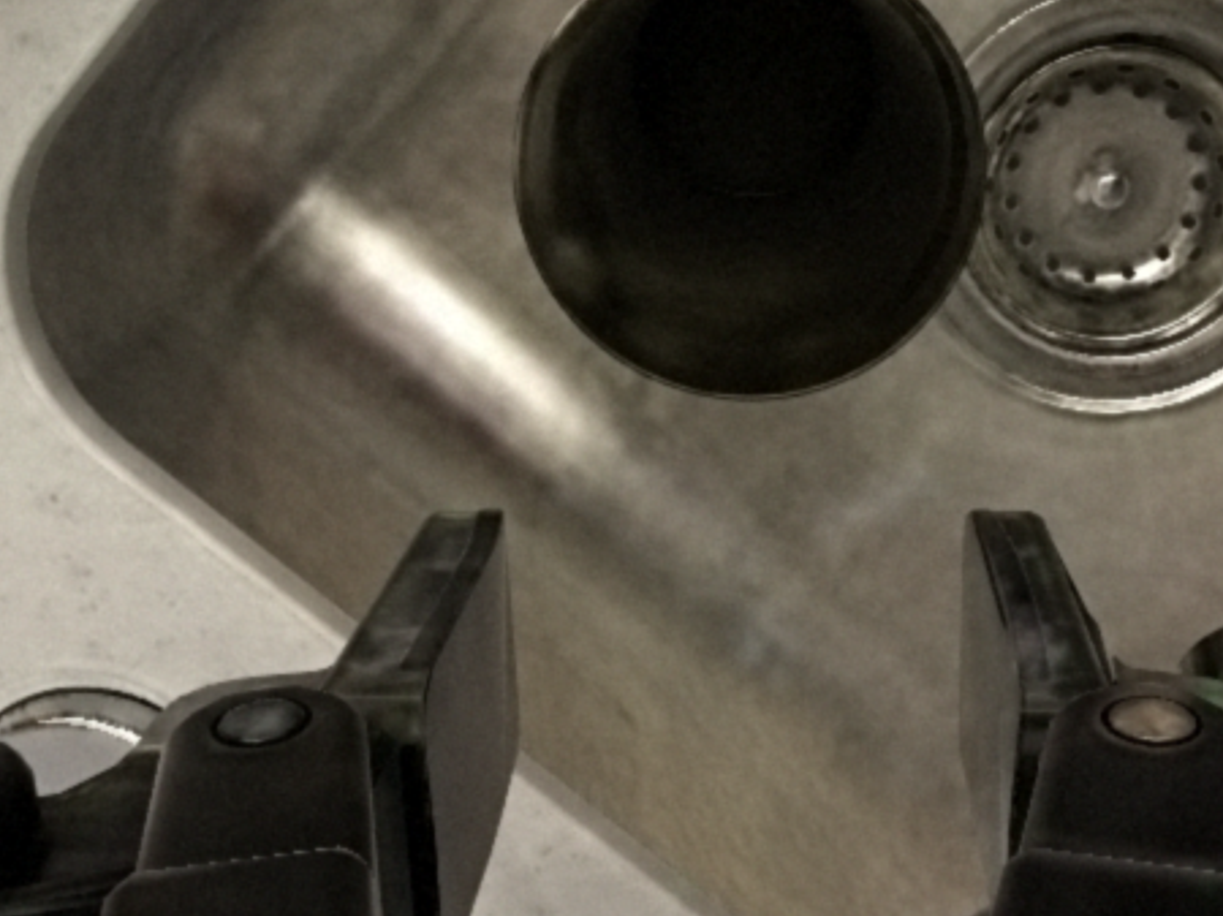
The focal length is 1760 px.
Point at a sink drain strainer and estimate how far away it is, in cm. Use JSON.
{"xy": [1077, 202], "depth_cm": 49.5}
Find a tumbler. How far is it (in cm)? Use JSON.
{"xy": [759, 96], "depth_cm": 44.9}
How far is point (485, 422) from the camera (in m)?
0.472
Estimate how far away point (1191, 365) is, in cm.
48.2
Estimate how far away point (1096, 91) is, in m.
0.484
